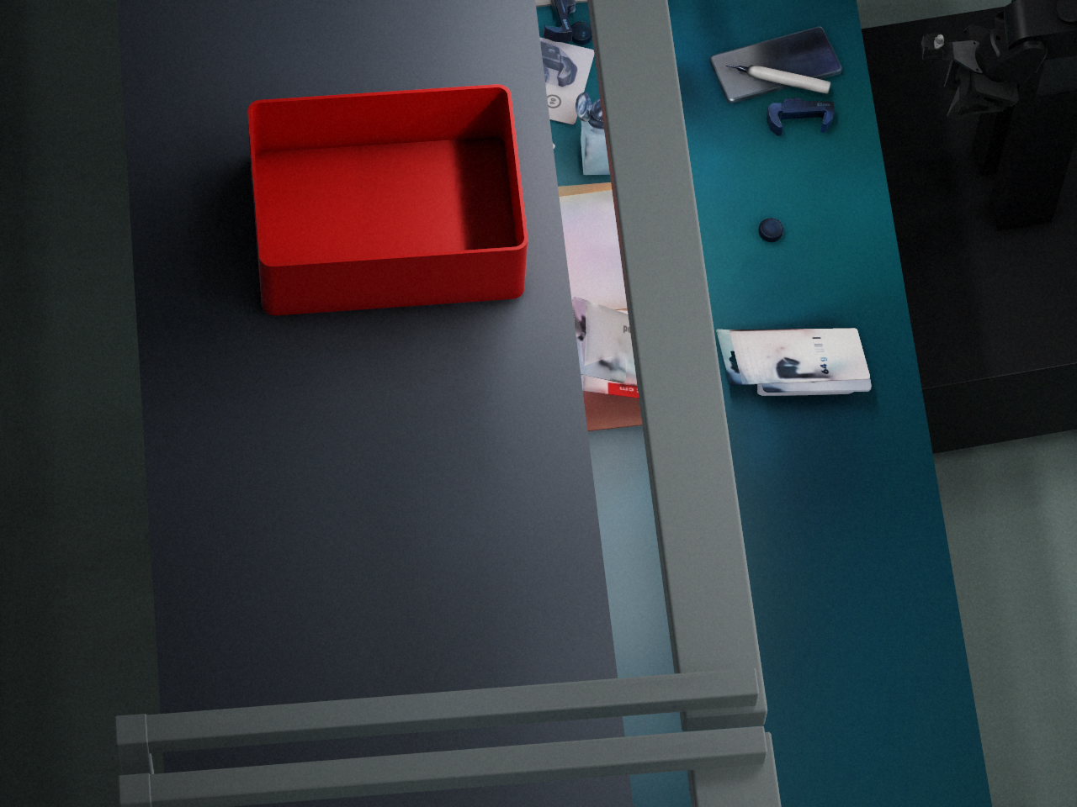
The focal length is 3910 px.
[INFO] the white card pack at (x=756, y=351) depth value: 4.89 m
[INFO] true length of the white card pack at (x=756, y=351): 0.18 m
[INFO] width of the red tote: 0.31 m
